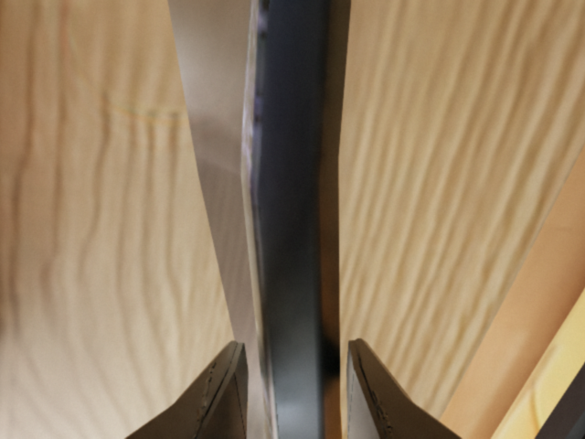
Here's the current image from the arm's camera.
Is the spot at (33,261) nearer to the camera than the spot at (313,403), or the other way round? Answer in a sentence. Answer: Between the spot at (33,261) and the spot at (313,403), the nearer to the camera turns out to be the spot at (313,403).
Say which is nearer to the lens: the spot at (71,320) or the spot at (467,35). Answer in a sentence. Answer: Comparing the spot at (71,320) with the spot at (467,35), the nearer to the camera is the spot at (467,35).
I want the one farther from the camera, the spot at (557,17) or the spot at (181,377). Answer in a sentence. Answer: Of the spot at (557,17) and the spot at (181,377), the more remote from the camera is the spot at (181,377).
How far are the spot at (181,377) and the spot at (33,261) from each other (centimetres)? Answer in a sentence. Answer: The distance separating the spot at (181,377) and the spot at (33,261) is roughly 5.5 cm.
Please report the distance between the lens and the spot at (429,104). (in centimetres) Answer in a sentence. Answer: The spot at (429,104) sits 16.9 cm from the camera.
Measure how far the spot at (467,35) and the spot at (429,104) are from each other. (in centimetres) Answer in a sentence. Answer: The distance of the spot at (467,35) from the spot at (429,104) is about 1.8 cm.
